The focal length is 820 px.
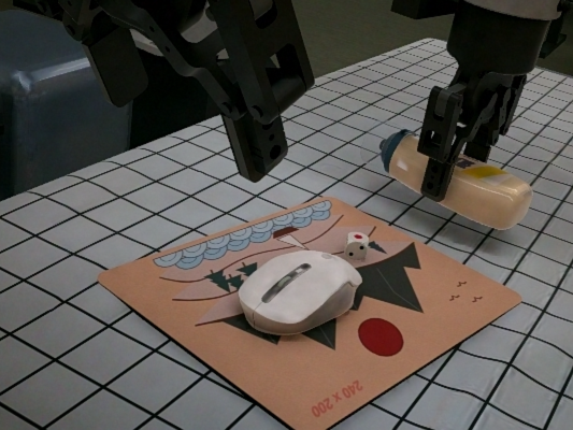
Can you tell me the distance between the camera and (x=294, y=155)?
837mm

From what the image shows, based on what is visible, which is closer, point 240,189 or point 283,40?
point 283,40

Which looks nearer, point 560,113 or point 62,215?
point 62,215

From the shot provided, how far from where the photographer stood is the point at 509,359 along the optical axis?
22.09 inches

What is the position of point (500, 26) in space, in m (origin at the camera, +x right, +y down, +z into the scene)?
(0.166, -0.147, 0.636)

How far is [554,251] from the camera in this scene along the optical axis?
733 mm

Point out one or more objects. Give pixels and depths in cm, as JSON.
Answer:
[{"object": "white mouse", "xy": [323, 286], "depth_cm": 55.6}, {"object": "white die", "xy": [355, 249], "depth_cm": 65.3}, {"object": "mayonnaise bottle", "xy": [491, 200], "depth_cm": 68.7}]

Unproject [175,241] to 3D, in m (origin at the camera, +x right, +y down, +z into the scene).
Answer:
(-0.086, 0.021, 0.641)

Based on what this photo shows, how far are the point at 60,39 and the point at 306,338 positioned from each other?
0.574 meters

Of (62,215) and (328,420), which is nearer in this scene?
(328,420)

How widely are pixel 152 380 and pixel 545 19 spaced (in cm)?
40.2

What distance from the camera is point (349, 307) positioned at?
1.915 feet

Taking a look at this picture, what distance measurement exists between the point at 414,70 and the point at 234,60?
3.121 feet

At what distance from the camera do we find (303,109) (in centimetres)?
96.2

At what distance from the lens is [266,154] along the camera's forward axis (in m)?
0.328

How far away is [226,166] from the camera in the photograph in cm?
78.6

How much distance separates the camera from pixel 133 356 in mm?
512

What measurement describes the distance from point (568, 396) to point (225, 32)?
0.385 metres
